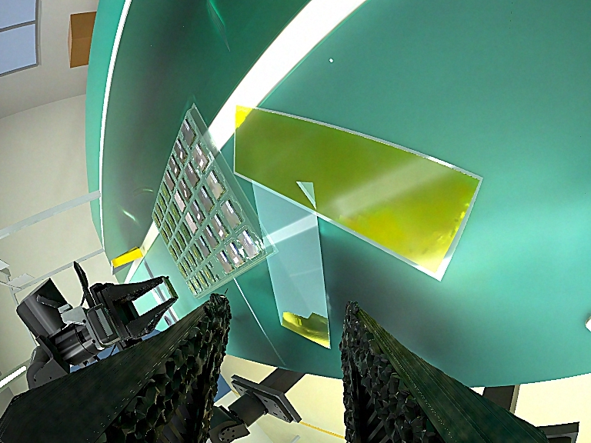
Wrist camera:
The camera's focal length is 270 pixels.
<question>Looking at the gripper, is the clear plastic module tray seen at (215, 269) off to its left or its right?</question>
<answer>Left, no doubt.</answer>
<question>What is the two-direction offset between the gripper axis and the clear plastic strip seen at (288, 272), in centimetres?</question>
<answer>You'd move 0.7 cm left and 10.1 cm down.</answer>
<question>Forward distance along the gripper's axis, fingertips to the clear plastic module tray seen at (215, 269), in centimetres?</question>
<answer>25.9 cm ahead.</answer>
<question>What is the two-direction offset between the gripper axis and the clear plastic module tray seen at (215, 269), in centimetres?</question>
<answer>It's 12.3 cm left and 16.7 cm down in the gripper's frame.</answer>
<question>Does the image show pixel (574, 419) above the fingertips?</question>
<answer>No.</answer>
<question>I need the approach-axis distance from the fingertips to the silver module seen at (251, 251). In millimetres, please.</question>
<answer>Roughly 189 mm.</answer>
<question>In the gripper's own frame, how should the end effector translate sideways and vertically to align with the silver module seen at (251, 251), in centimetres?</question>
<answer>In the gripper frame, pointing the fingers straight at the silver module seen at (251, 251) calls for a shift of 5.0 cm left and 8.9 cm down.</answer>
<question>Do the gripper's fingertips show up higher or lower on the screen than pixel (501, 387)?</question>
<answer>In the image, the gripper's fingertips appear higher than pixel (501, 387).</answer>
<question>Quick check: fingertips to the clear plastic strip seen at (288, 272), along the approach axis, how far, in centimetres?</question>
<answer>The clear plastic strip seen at (288, 272): 16.5 cm.</answer>
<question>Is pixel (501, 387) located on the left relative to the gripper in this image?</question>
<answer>No.</answer>
